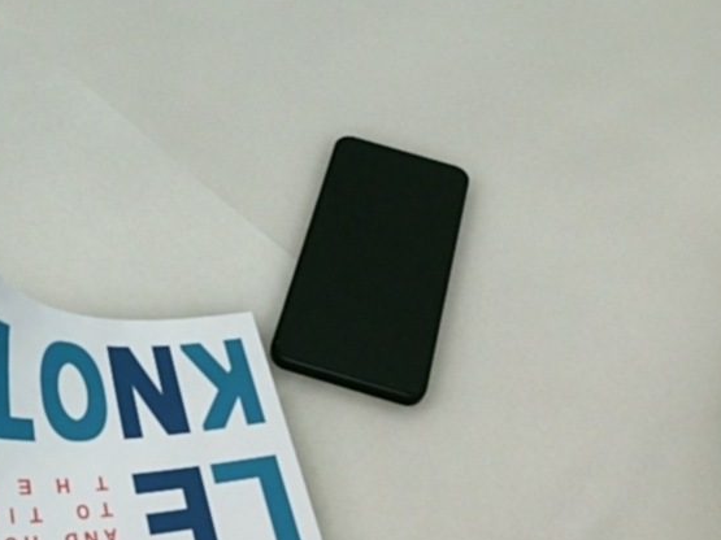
What's the minimum gripper opening that fits around the black phone in millimetres? Digits only.
=> 71
